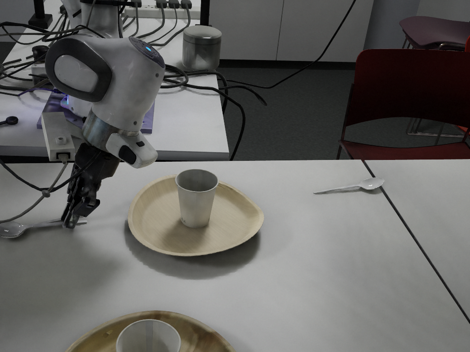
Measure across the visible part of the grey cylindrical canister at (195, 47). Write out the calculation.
Actual span: about 10.9 cm
Edge pixels: (182, 47), (220, 49)
Span in pixels = sqrt((220 - 182)^2 + (49 - 47)^2) = 38 px
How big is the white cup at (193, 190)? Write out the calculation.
Actual span: about 10.8 cm
Edge pixels: (185, 225), (199, 169)
Span in pixels = sqrt((199 - 185)^2 + (225 - 169)^2) = 58 px
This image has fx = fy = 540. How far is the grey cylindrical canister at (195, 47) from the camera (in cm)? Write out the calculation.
Depth = focal length * actual span / span in pixels = 540 * 10.9 / 38 = 154.9 cm
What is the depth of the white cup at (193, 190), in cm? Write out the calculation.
Depth = focal length * actual span / span in pixels = 540 * 10.8 / 58 = 100.6 cm
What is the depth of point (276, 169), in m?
1.204
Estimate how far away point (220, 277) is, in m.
0.903
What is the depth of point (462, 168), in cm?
127.3
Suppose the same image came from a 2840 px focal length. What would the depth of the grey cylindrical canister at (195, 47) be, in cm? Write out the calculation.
Depth = focal length * actual span / span in pixels = 2840 * 10.9 / 38 = 814.6 cm
